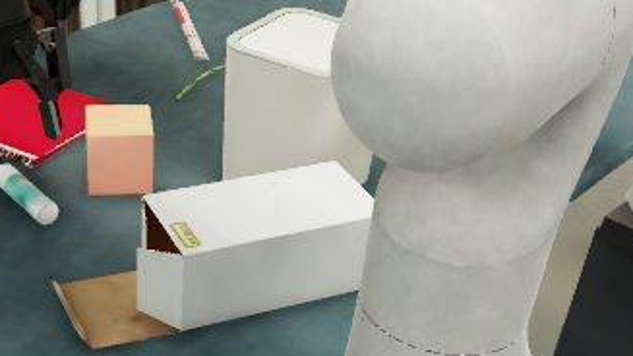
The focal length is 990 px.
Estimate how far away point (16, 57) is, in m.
0.945
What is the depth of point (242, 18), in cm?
144.6
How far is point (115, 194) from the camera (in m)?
1.040
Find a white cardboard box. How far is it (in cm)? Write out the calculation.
Position in the image: (204, 238)
Edges: (199, 185), (230, 318)
Size in pixels = √((230 − 199)² + (318 − 185)²) = 137 px
Real size ≈ 12.6 cm
Depth = focal length × real size ÷ size in pixels = 990 × 12.6 ÷ 137 = 91.1 cm
